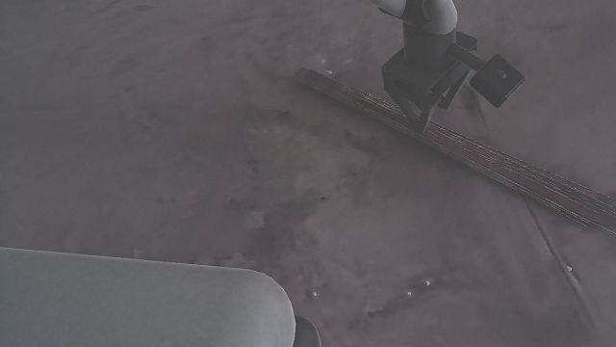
Question: Can you estimate how far point [543, 191] is from the long dark grooved strip @ [461, 148] in millimeters? Number only.
Answer: 111

Question: Looking at this photo, what's the depth of the long dark grooved strip @ [461, 148] in millimeters? Number only.
Answer: 781

Question: Verify: point [457, 73] has smaller depth from the camera than point [9, 325]. Return a boolean.
Answer: false

